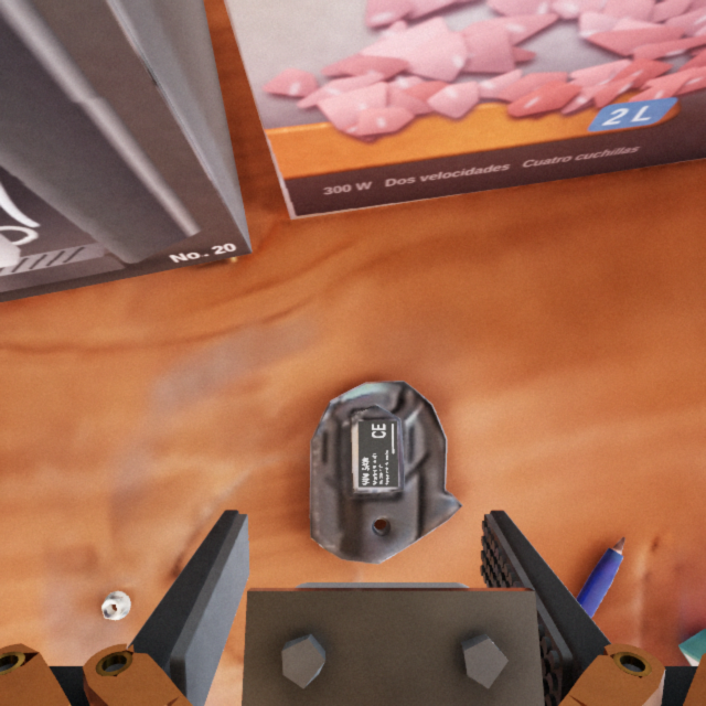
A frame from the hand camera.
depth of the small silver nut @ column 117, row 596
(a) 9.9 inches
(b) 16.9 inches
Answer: a
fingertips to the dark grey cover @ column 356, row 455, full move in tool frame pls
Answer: 0.1 inches to the left / 0.0 inches up / 2.6 inches forward.
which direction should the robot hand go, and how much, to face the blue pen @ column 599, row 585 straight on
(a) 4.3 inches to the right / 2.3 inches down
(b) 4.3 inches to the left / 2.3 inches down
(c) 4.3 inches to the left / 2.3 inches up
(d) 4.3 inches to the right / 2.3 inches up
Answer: a
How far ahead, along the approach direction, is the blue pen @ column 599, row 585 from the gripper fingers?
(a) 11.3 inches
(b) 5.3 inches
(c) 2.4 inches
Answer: c
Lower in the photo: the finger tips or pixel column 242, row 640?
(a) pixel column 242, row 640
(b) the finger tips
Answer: a
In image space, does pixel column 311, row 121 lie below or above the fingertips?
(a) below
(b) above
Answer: b
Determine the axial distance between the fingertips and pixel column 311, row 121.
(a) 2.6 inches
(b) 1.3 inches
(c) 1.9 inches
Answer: c
